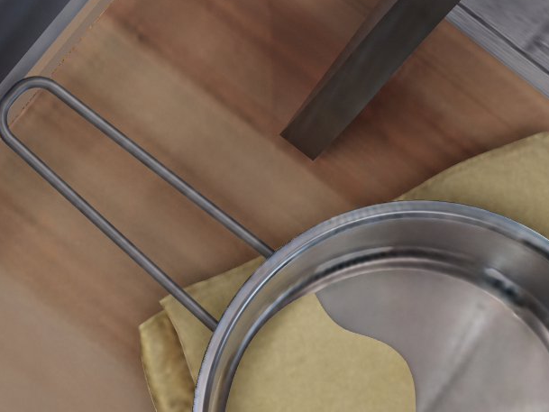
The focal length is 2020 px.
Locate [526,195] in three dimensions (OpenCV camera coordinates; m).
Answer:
(0.057, -0.002, 0.455)

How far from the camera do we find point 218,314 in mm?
442

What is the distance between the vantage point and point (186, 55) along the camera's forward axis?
0.46 metres

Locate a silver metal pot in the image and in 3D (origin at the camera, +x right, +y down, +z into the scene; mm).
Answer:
(476, 352), at (45, 33, 447)

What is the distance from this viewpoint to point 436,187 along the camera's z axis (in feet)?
1.49

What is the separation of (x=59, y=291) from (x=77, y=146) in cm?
3.3

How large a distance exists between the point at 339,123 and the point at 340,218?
20mm

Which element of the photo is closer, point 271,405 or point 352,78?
point 352,78

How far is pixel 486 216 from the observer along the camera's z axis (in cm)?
42.4

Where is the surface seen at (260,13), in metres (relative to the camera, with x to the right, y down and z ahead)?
(-0.003, -0.044, 0.461)

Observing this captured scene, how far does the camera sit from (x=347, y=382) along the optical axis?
1.452 ft

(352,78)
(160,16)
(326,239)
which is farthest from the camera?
(160,16)

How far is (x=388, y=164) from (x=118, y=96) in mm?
63

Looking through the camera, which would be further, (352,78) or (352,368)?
(352,368)

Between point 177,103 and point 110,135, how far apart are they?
0.138 feet

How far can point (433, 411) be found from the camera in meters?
0.44

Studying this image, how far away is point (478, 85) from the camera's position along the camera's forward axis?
464 millimetres

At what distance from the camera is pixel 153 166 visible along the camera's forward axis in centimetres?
41.8
